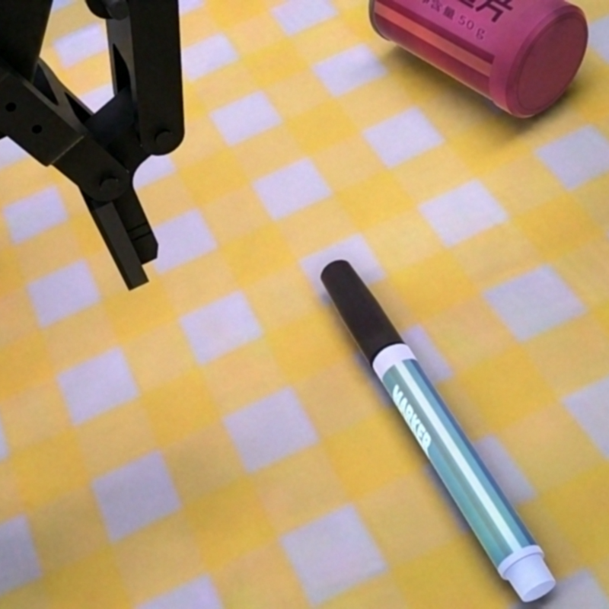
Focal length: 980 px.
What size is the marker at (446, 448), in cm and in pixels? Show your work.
Physical span ~ 10.0 cm
Opposite edges: (382, 350), (542, 595)
Apparent span = sqrt((542 - 382)**2 + (595 - 350)**2) = 293 px
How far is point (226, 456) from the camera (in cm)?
36.5
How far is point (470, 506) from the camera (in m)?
0.317
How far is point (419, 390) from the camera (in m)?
0.344
